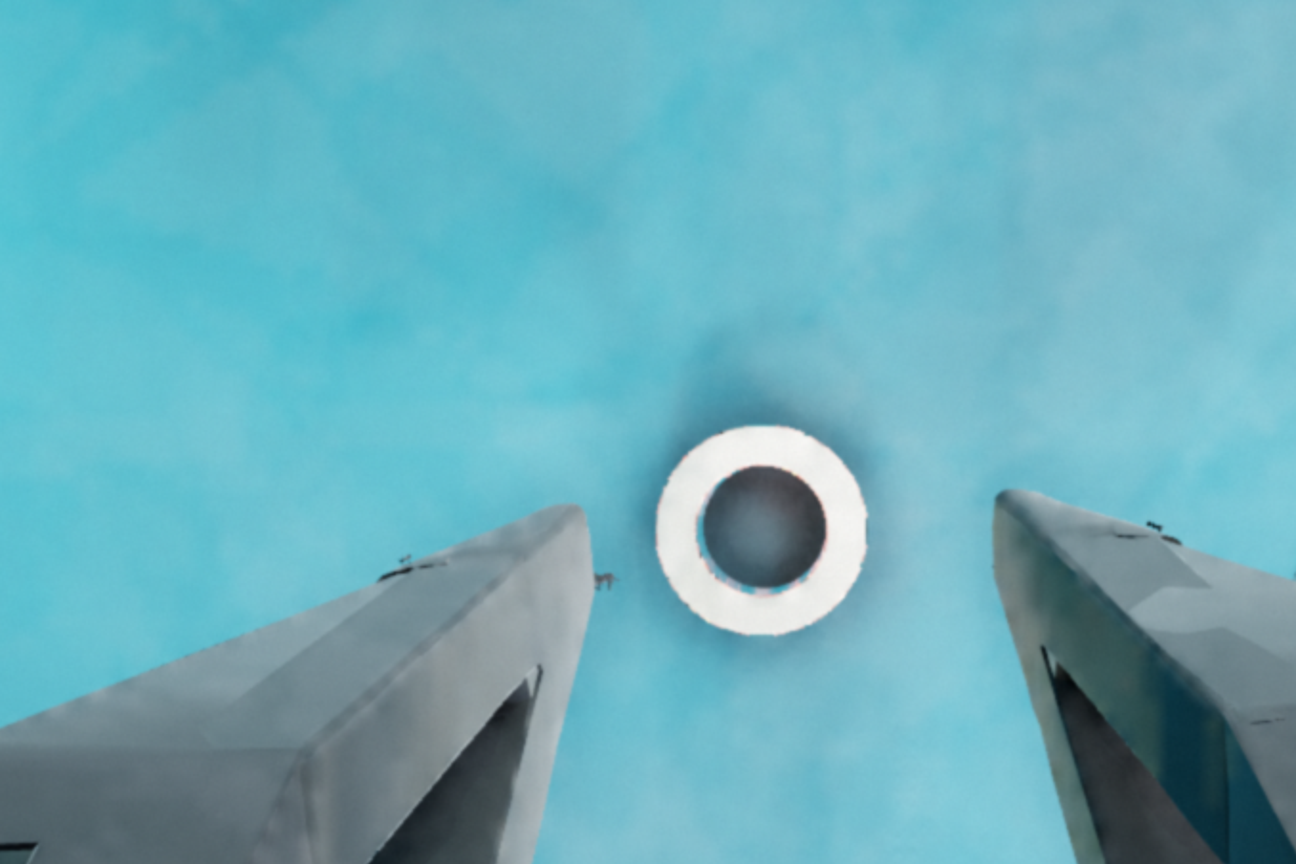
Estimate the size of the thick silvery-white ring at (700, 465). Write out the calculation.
Actual size ≈ 2.5 cm
Edge pixels: (761, 424), (761, 636)
Size in the image = 636 - 424 = 212 px
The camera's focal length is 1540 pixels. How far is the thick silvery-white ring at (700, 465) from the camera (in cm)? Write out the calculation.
Distance = focal length * actual size / size in the image = 1540 * 2.5 / 212 = 18.2 cm
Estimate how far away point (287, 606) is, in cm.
19.1
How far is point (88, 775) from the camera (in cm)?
9.0
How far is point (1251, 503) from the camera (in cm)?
19.3
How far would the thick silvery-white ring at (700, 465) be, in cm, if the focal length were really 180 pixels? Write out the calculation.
Distance = focal length * actual size / size in the image = 180 * 2.5 / 212 = 2.1 cm
